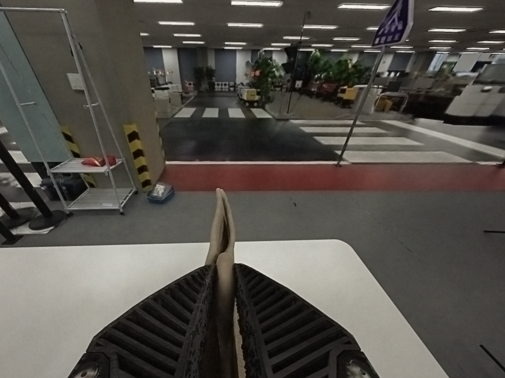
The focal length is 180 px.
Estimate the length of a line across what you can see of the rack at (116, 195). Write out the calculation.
Actual size ≈ 61.8 cm
Opposite edges: (24, 121), (96, 88)
Size in pixels = √((96 - 24)² + (121 - 88)²) = 79 px
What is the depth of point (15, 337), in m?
0.357
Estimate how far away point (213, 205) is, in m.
2.007
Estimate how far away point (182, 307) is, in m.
0.060
